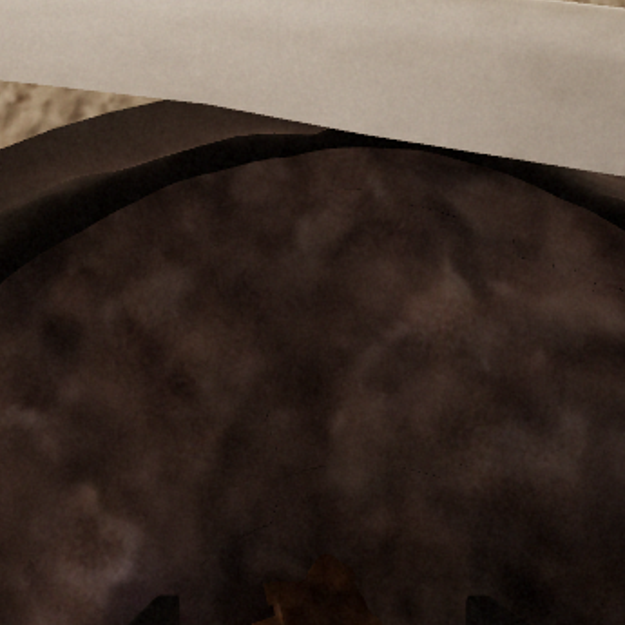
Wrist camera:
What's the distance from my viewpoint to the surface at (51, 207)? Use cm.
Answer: around 10.0 cm
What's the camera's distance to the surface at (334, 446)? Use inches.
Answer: around 3.8 in
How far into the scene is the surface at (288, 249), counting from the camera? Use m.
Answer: around 0.101 m
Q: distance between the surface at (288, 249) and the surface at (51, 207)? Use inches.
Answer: around 1.7 in
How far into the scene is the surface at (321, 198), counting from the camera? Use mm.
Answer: around 101 mm
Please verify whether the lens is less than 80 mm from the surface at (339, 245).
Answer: no
